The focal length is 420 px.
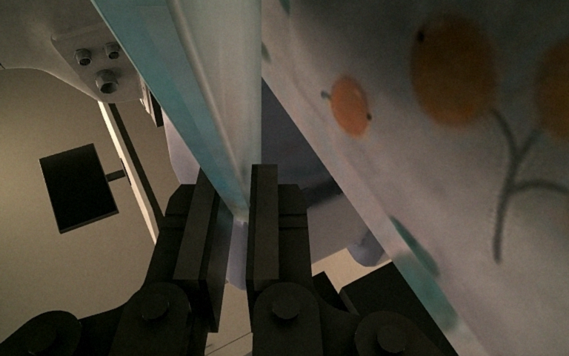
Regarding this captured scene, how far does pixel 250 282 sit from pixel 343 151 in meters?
0.10

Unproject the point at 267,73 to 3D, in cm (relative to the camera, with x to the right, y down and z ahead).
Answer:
(-0.8, -5.3, 21.0)

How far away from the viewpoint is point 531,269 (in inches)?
4.20

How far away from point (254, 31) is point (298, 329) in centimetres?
12.1

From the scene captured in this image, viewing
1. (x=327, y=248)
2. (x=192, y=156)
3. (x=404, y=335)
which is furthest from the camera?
(x=327, y=248)

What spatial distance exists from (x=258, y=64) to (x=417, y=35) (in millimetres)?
67

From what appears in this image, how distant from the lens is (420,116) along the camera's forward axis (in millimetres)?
124

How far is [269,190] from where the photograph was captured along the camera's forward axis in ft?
0.33

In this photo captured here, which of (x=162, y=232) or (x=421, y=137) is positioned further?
(x=421, y=137)

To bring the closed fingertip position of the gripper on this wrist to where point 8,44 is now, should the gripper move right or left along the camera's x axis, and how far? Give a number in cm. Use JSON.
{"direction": "left", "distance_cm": 26.1}

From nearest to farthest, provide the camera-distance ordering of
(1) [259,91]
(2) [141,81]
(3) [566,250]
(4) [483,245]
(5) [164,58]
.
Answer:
(5) [164,58] < (3) [566,250] < (4) [483,245] < (1) [259,91] < (2) [141,81]

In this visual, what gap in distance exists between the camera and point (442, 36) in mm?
107

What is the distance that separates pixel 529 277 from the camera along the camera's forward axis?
0.11m

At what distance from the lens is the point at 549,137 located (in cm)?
9.0

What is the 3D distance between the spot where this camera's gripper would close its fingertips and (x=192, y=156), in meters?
0.26

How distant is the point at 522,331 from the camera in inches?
4.60

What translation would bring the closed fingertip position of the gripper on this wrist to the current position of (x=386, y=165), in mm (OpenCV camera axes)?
(47, -12, 35)

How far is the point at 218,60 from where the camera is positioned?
65mm

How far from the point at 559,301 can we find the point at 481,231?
2.5 centimetres

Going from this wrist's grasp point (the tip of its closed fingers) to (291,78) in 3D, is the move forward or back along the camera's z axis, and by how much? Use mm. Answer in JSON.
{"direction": "forward", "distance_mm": 78}

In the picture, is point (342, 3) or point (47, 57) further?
point (47, 57)

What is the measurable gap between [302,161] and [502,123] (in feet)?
0.76

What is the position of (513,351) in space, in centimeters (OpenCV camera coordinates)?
(6.7, 5.1, 12.3)

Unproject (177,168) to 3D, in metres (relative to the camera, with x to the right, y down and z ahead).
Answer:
(-0.119, -0.010, 0.467)

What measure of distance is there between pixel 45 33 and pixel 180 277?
425mm

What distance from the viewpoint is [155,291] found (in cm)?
7.9

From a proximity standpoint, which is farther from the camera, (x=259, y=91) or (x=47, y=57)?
(x=47, y=57)
